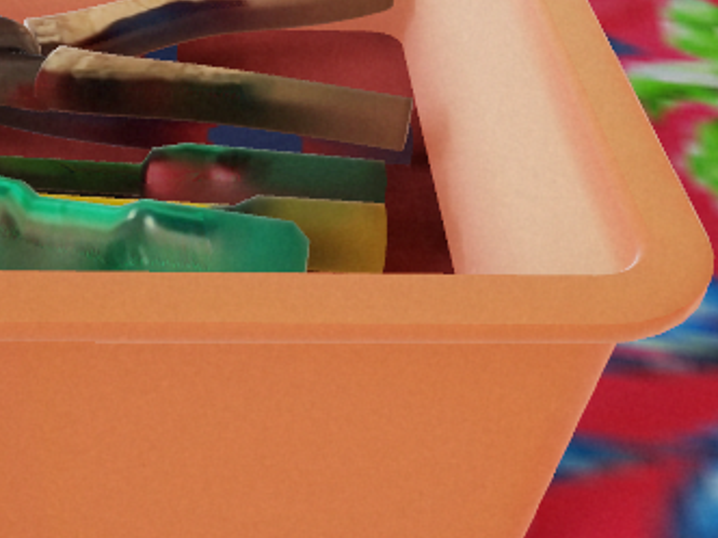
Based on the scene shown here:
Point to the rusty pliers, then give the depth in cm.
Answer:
(85,39), 29.4 cm

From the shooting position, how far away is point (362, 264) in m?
0.26

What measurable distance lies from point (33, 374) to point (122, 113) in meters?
0.12

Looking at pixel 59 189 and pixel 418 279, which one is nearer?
pixel 418 279

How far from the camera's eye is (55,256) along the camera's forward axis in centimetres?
23.6

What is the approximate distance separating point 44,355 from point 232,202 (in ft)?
0.33

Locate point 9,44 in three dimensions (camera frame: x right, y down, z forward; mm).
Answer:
(-76, -49, 292)

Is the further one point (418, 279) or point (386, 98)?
point (386, 98)

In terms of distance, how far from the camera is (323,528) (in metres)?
0.20

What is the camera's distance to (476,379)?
0.574ft

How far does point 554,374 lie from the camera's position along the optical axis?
0.17m

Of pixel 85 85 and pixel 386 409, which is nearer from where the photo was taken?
pixel 386 409

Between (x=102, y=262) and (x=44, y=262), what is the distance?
0.01m

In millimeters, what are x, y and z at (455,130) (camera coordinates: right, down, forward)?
(20, -28, 276)

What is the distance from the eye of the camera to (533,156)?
0.22m

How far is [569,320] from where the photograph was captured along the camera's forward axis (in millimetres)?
157

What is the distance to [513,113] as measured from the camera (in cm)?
23.4
